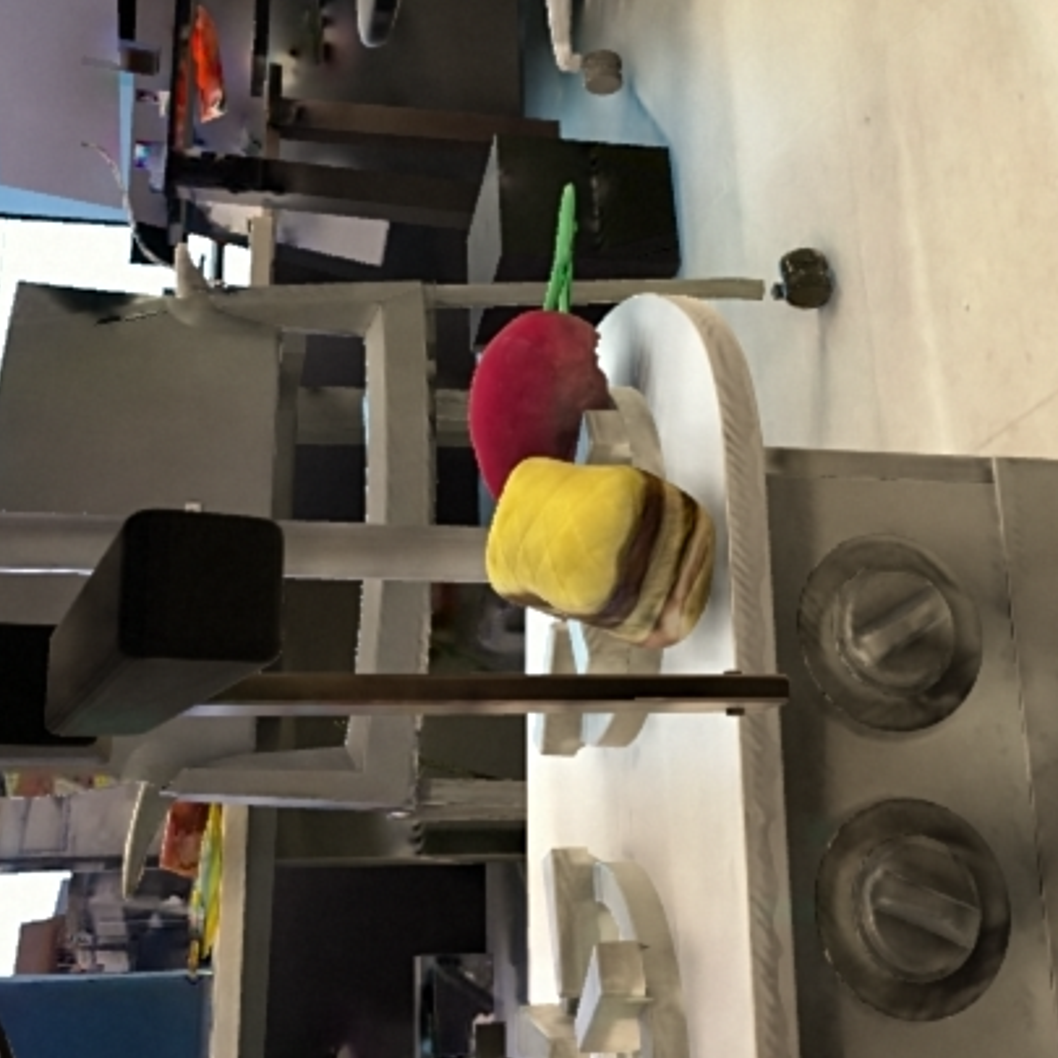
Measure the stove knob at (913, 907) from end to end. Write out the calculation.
Physical size ≈ 3.6 cm
Endpoints: (851, 907), (979, 907)
Size in pixels = 979 − 851 = 128 px
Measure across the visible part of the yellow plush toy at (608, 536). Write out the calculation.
Physical size ≈ 4.7 cm
Endpoints: (579, 621), (632, 467)
Size in pixels = √((632 − 579)² + (621 − 467)²) = 163 px
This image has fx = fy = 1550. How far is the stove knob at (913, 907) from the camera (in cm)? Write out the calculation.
Depth = focal length × physical size / size in pixels = 1550 × 3.6 / 128 = 43.6 cm
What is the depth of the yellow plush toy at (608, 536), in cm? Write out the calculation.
Depth = focal length × physical size / size in pixels = 1550 × 4.7 / 163 = 44.7 cm
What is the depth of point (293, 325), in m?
1.526
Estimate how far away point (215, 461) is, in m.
1.428
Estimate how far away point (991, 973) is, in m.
0.434
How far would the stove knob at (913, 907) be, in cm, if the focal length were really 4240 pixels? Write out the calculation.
Depth = focal length × physical size / size in pixels = 4240 × 3.6 / 128 = 119.2 cm
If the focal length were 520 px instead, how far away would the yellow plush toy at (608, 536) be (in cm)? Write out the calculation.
Depth = focal length × physical size / size in pixels = 520 × 4.7 / 163 = 15.0 cm
